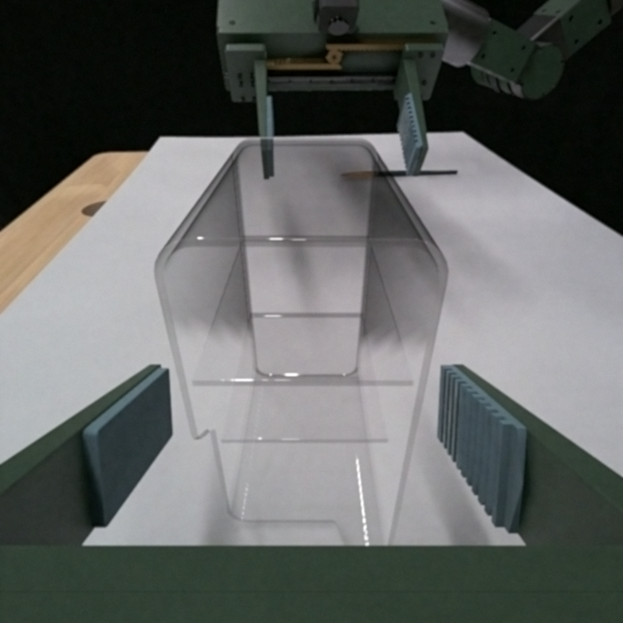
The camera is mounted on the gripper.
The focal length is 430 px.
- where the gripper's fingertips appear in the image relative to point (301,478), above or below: above
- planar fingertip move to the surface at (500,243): 16.7 centimetres right, 4.8 centimetres up
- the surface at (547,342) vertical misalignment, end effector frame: 1.1 centimetres down
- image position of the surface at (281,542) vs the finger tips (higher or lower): lower
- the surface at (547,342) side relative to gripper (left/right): right
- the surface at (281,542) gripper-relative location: 1.0 centimetres left, 6.3 centimetres down, 1.8 centimetres forward
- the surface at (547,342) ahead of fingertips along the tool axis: 12.7 centimetres
